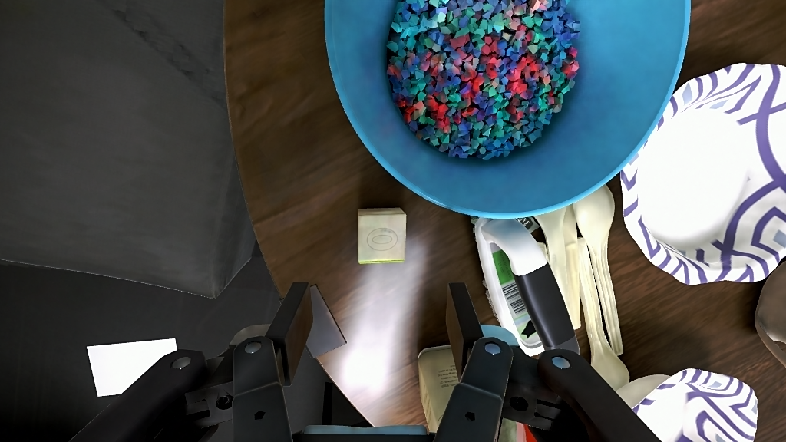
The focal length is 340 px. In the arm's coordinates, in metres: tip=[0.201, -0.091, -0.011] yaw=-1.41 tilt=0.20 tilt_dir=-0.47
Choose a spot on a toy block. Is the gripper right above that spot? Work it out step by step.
Toy block: at (378, 237)
Where the gripper would land: (372, 259)
Gap right in the picture ≈ 0.004 m
Gap up in the picture ≈ 0.013 m
Picture right, in the arm's axes = (cos(yaw), sin(yaw)) = (cos(-1.41), sin(-1.41)) = (0.160, -0.987)
Picture up, in the arm's axes = (-sin(yaw), cos(yaw)) = (0.987, 0.160)
Move = gap right * picture right + gap up * picture up = 0.004 * (0.160, -0.987) + 0.013 * (0.987, 0.160) = (0.013, -0.002) m
Target = tip + move = (0.201, -0.091) + (0.013, -0.002) = (0.214, -0.093) m
Distance to move = sqrt(0.013^2 + (-0.002)^2) = 0.013 m
Lined up (within 0.02 m)? 0.013 < 0.02, so yes
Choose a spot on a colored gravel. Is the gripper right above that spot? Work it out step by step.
Colored gravel: at (508, 84)
Where the gripper would land: (372, 259)
Gap right in the picture ≈ 0.085 m
Gap up in the picture ≈ 0.105 m
Picture right, in the arm's axes = (cos(yaw), sin(yaw)) = (cos(-1.41), sin(-1.41)) = (0.160, -0.987)
Picture up, in the arm's axes = (-sin(yaw), cos(yaw)) = (0.987, 0.160)
Move = gap right * picture right + gap up * picture up = 0.085 * (0.160, -0.987) + 0.105 * (0.987, 0.160) = (0.117, -0.067) m
Target = tip + move = (0.201, -0.091) + (0.117, -0.067) = (0.318, -0.158) m
Distance to move = sqrt(0.117^2 + (-0.067)^2) = 0.135 m
Lined up (within 0.02 m)? 0.135 >= 0.02, so no
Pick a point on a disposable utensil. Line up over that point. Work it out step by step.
Disposable utensil: at (609, 363)
Where the gripper would land: (372, 259)
Gap right in the picture ≈ 0.184 m
Gap up in the picture ≈ -0.097 m
Picture right, in the arm's axes = (cos(yaw), sin(yaw)) = (cos(-1.41), sin(-1.41)) = (0.160, -0.987)
Picture up, in the arm's axes = (-sin(yaw), cos(yaw)) = (0.987, 0.160)
Move = gap right * picture right + gap up * picture up = 0.184 * (0.160, -0.987) + (-0.097) * (0.987, 0.160) = (-0.066, -0.197) m
Target = tip + move = (0.201, -0.091) + (-0.066, -0.197) = (0.135, -0.288) m
Distance to move = sqrt((-0.066)^2 + (-0.197)^2) = 0.208 m
Already lined up (within 0.02 m)? 0.208 >= 0.02, so no
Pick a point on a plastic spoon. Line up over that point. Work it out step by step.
Plastic spoon: at (598, 212)
Where the gripper would land: (372, 259)
Gap right in the picture ≈ 0.155 m
Gap up in the picture ≈ 0.025 m
Picture right, in the arm's axes = (cos(yaw), sin(yaw)) = (cos(-1.41), sin(-1.41)) = (0.160, -0.987)
Picture up, in the arm's axes = (-sin(yaw), cos(yaw)) = (0.987, 0.160)
Move = gap right * picture right + gap up * picture up = 0.155 * (0.160, -0.987) + 0.025 * (0.987, 0.160) = (0.049, -0.149) m
Target = tip + move = (0.201, -0.091) + (0.049, -0.149) = (0.250, -0.240) m
Distance to move = sqrt(0.049^2 + (-0.149)^2) = 0.157 m
Already lined up (within 0.02 m)? 0.157 >= 0.02, so no
